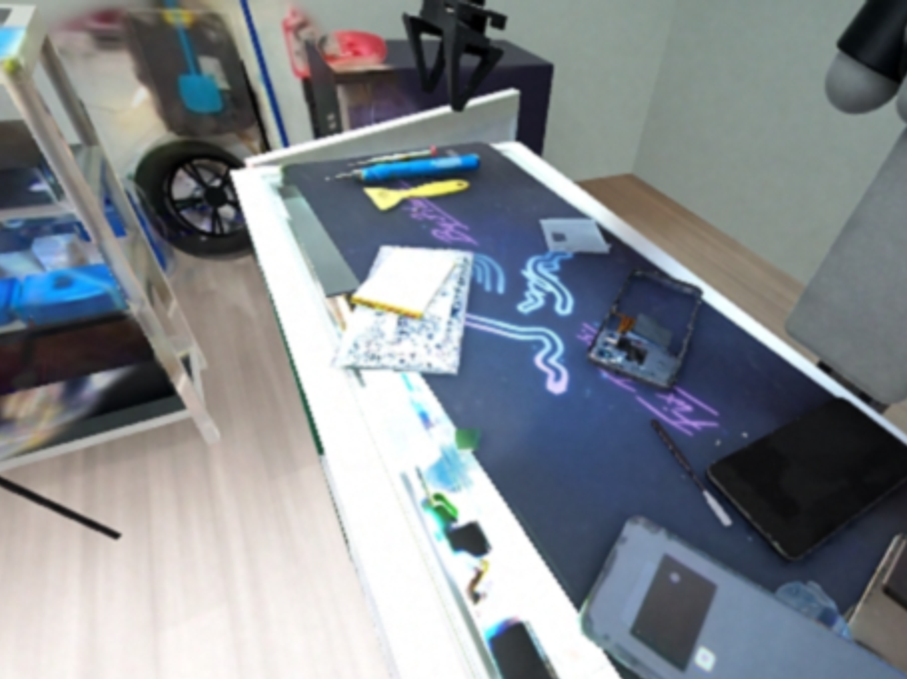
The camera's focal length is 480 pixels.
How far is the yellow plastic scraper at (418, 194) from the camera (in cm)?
59.1
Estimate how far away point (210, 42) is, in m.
1.837
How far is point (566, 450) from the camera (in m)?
0.340
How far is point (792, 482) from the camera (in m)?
0.329
